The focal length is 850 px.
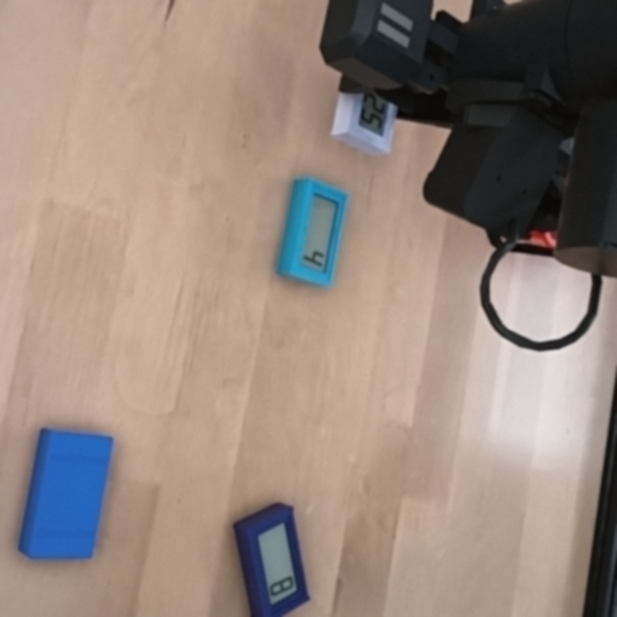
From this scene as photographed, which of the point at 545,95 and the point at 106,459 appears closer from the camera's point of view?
the point at 545,95

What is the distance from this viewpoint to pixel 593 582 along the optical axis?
0.718m

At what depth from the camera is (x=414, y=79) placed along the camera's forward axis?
40.1 centimetres

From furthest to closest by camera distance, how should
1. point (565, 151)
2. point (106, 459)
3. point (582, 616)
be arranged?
point (582, 616), point (565, 151), point (106, 459)

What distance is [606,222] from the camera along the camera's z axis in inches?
12.80

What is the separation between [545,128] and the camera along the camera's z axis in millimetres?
398

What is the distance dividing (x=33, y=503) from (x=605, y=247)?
0.928ft

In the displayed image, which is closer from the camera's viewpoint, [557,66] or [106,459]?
[557,66]

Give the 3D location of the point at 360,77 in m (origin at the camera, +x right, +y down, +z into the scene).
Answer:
(0.024, -0.107, 0.392)

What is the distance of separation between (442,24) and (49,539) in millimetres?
312

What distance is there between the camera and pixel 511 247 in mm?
397

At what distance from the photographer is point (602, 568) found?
714 mm

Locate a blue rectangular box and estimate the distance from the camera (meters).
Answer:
(51, 521), 0.404 meters

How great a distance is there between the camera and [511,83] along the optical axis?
381 millimetres

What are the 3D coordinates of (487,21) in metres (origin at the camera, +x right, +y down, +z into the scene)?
(0.084, -0.136, 0.400)

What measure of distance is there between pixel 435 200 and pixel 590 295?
3.32 inches

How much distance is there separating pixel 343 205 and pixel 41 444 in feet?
0.742

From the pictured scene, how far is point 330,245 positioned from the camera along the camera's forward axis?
0.514 m
